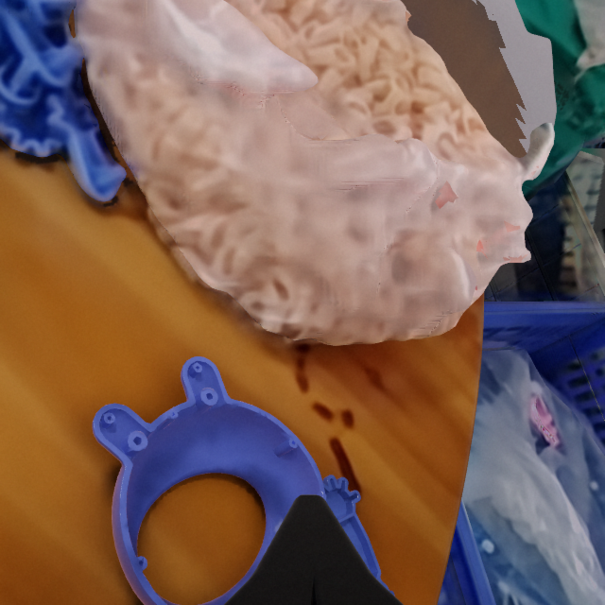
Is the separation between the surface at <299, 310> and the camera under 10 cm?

no

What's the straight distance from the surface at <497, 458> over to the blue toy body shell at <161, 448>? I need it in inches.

31.7 in

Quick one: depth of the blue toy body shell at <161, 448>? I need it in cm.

18.7 cm

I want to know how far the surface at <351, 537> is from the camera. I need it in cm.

21.7 cm

